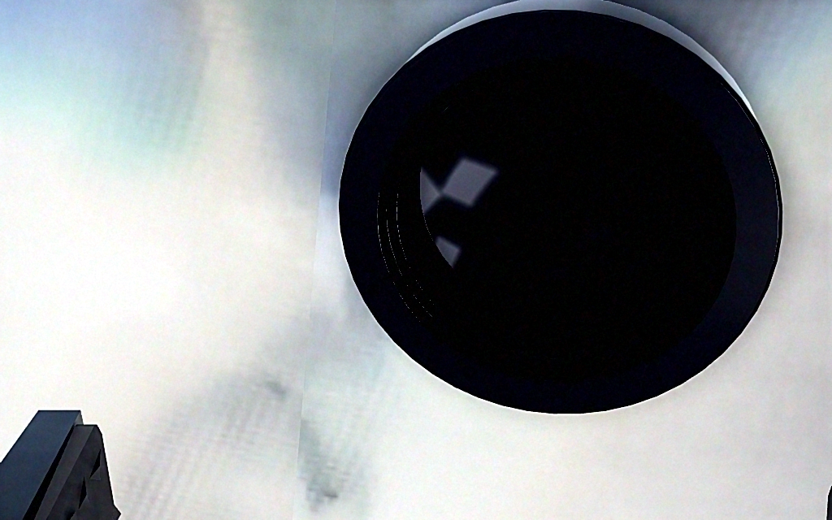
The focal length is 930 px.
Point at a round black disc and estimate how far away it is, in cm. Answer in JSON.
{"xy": [522, 244], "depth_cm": 15.6}
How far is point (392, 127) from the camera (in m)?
0.132
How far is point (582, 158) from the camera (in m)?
0.148
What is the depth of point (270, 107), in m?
0.158
